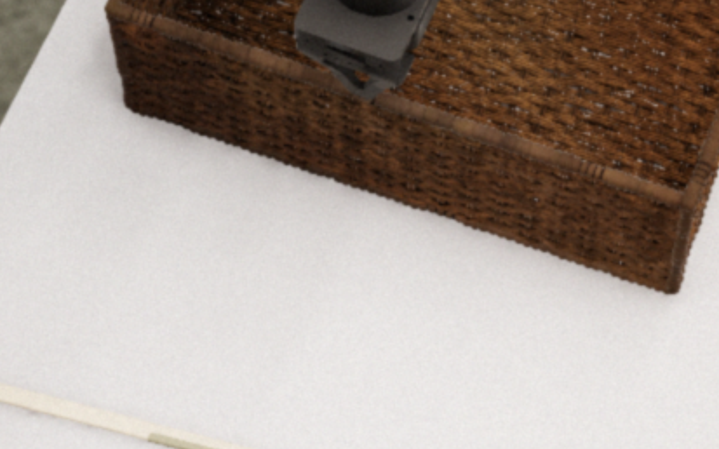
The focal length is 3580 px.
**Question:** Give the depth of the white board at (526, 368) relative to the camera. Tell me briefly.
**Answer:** Somewhere near 2.21 meters.

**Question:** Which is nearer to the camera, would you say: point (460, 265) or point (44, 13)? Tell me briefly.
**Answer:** Closer: point (460, 265)

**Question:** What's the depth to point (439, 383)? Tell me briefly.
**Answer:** Maybe 2.21 meters.

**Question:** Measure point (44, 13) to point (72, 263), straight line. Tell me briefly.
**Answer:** My estimate is 0.86 meters.

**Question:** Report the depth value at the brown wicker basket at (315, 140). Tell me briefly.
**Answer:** Its depth is about 2.24 meters.

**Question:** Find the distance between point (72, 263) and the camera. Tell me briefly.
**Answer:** 2.25 meters or so.

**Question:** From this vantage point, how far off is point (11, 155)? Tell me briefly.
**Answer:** 2.29 meters from the camera.

